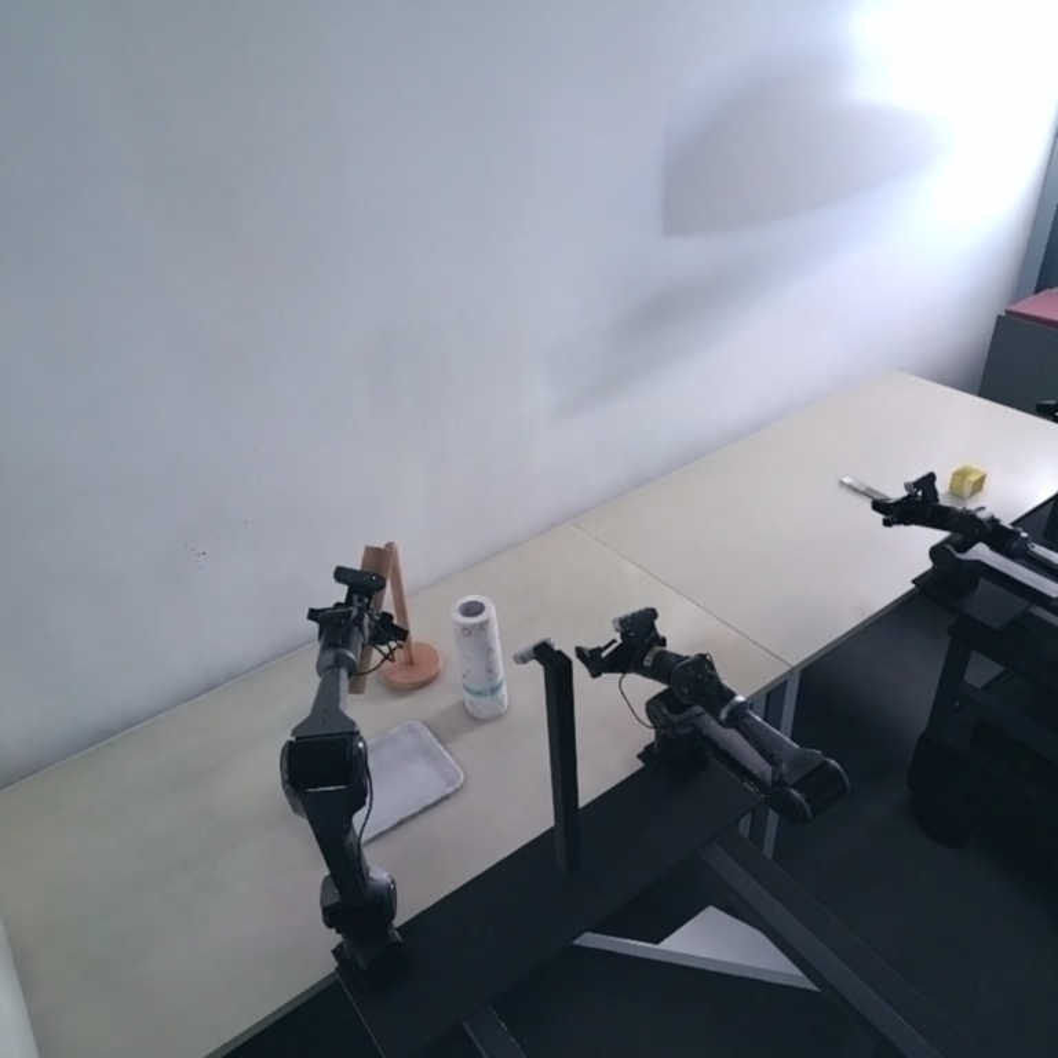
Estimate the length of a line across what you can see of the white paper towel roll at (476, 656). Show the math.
Actual size ≈ 8.0 cm
Opposite edges: (458, 660), (501, 653)
Size in the image = √((501 − 458)² + (660 − 653)²) = 44 px
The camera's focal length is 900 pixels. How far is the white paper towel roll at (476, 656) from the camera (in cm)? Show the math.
Distance from the camera = focal length × actual size ÷ size in the image = 900 × 8.0 ÷ 44 = 163.6 cm
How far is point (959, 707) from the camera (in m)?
2.34
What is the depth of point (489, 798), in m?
1.60
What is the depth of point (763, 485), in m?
2.37
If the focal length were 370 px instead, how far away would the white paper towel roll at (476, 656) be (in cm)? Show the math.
Distance from the camera = focal length × actual size ÷ size in the image = 370 × 8.0 ÷ 44 = 67.3 cm
